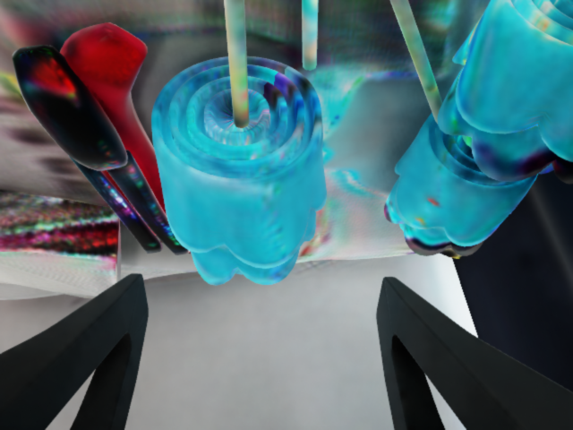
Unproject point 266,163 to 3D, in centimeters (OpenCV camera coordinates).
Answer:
(-0.5, -1.3, 10.9)

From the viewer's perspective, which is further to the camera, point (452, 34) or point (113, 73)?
point (452, 34)

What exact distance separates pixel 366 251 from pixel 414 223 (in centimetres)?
8.7

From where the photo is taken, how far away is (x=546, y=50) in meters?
0.10

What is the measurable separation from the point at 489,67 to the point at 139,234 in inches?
5.71

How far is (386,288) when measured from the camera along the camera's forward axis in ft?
0.36

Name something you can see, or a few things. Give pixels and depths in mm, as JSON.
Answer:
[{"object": "long thin stick", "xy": [310, 49], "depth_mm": 122}, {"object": "paper rose", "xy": [252, 226], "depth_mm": 119}]

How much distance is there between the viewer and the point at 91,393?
0.10 meters

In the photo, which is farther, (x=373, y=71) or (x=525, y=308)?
(x=525, y=308)

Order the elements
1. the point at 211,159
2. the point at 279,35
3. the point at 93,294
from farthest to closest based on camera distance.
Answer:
the point at 93,294 > the point at 279,35 > the point at 211,159

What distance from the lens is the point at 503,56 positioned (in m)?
0.11

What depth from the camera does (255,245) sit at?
0.12m

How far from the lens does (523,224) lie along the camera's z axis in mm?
250

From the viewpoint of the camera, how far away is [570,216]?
0.595 feet

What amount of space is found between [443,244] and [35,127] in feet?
0.53

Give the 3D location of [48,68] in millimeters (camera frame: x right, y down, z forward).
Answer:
(-60, -37, 111)

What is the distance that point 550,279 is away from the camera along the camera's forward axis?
233mm

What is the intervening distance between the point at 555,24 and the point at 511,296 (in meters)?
0.18
